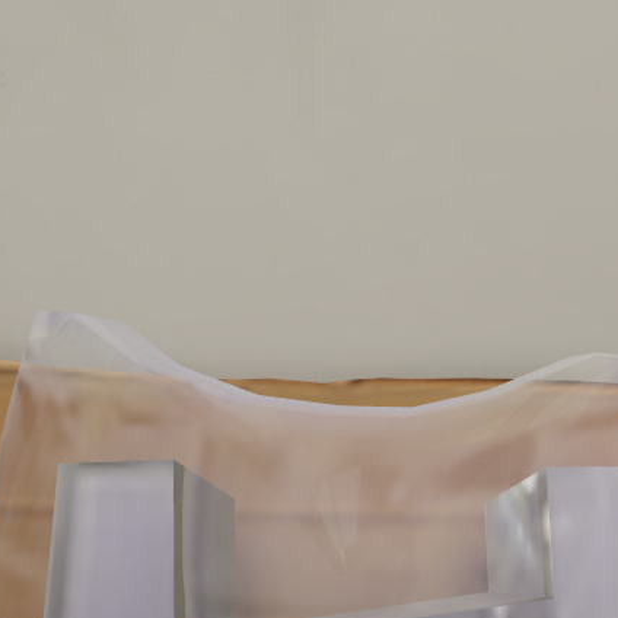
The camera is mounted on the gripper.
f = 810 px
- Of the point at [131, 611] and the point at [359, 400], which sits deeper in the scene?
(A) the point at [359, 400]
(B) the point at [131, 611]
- (A)
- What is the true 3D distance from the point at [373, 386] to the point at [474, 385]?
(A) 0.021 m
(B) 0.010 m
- (A)
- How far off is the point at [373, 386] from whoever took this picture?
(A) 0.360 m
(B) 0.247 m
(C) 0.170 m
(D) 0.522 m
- (C)
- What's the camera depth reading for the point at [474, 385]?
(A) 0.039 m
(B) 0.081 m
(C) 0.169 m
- (C)
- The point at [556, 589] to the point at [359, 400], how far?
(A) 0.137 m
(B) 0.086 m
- (B)
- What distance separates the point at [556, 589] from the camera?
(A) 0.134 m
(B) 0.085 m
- (B)
